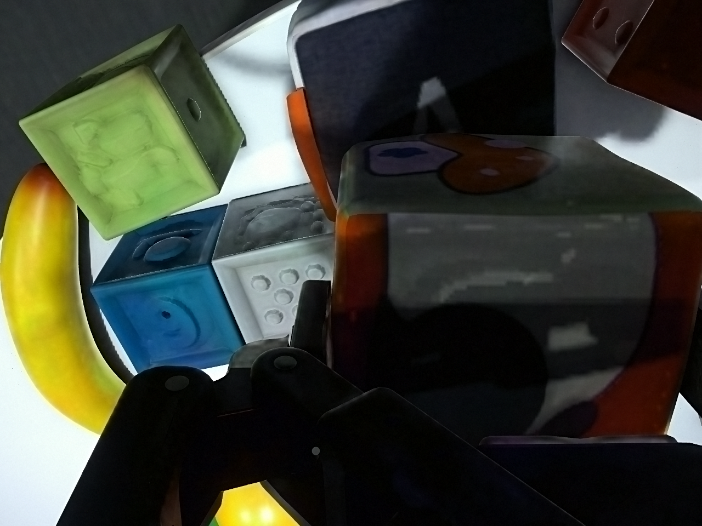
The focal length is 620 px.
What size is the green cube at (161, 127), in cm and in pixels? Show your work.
Actual size ≈ 7.5 cm
Endpoints: (61, 183), (221, 94)
Size in the image = √((221 - 61)² + (183 - 94)²) = 183 px
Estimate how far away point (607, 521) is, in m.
0.078
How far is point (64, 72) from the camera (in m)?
0.991
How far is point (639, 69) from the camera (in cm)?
21.4
